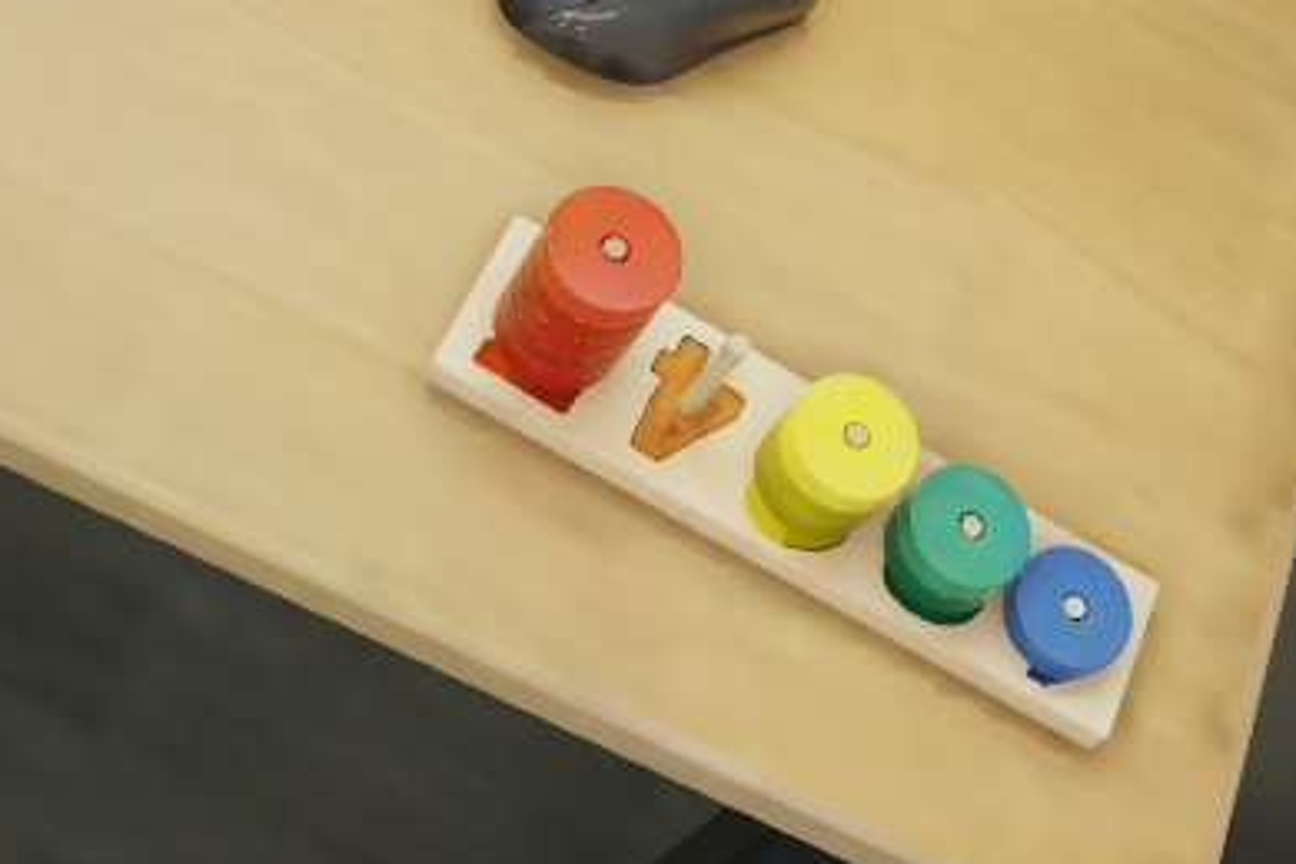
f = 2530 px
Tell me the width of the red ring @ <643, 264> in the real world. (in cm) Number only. 3.7
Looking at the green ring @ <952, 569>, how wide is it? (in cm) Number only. 3.8
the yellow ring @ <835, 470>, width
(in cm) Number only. 3.7
